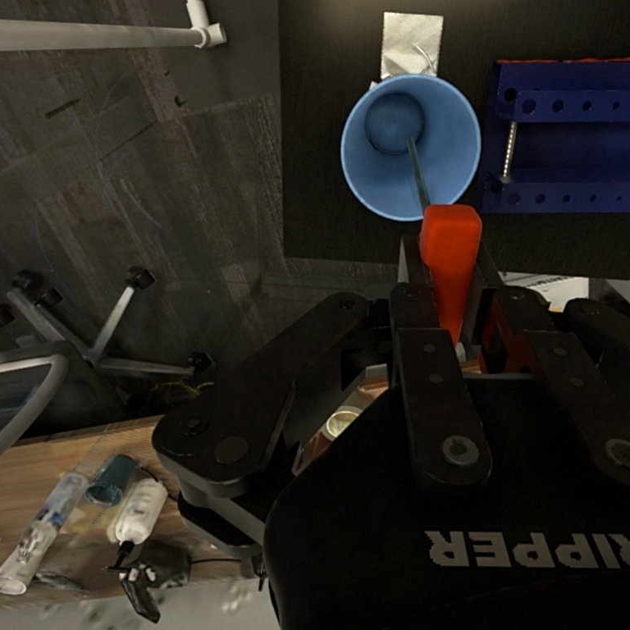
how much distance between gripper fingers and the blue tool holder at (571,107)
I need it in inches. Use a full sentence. Distance from the claw tips to the blue tool holder is estimated at 9.5 inches.
